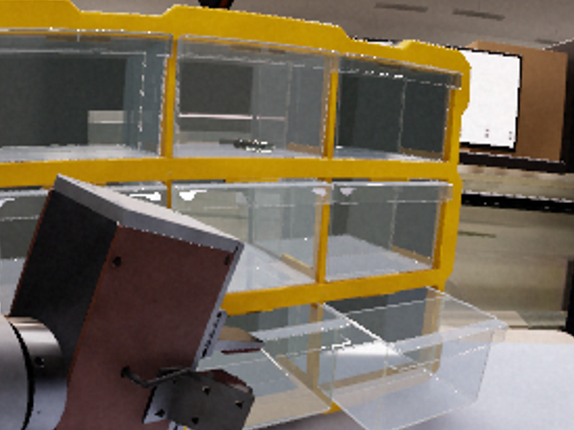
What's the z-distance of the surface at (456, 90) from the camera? 440 mm.
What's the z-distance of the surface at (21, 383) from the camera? 153 mm.
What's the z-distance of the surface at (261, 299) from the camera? 388 mm.
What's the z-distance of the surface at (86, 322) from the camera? 175 mm.
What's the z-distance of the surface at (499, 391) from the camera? 479 mm.
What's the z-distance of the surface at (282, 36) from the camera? 358 mm.
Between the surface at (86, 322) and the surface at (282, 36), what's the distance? 251 mm.
